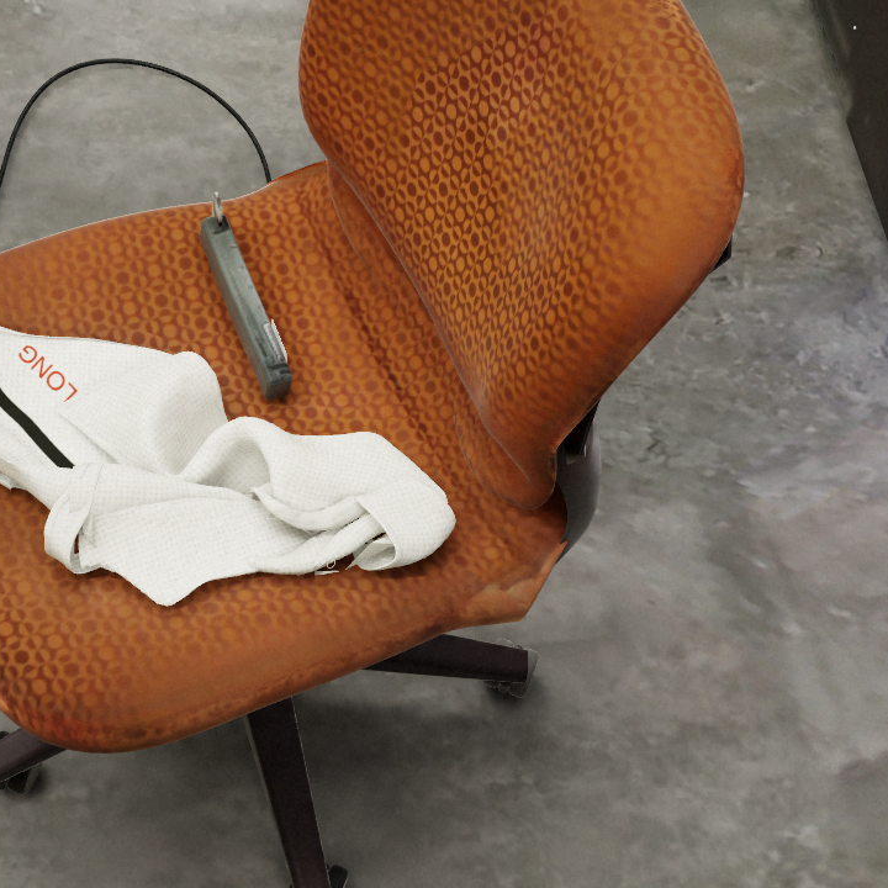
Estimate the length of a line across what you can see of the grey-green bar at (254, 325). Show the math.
Actual size ≈ 18.2 cm
Opposite edges: (208, 217), (284, 395)
Apparent size = √((284 - 208)² + (395 - 217)²) = 194 px
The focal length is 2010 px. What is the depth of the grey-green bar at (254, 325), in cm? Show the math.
Distance = focal length × actual size / apparent size = 2010 × 18.2 / 194 = 188.6 cm
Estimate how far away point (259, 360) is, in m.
1.775
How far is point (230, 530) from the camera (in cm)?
165.8
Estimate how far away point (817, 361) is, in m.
2.543
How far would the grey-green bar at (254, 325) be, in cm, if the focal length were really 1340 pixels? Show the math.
Distance = focal length × actual size / apparent size = 1340 × 18.2 / 194 = 125.7 cm
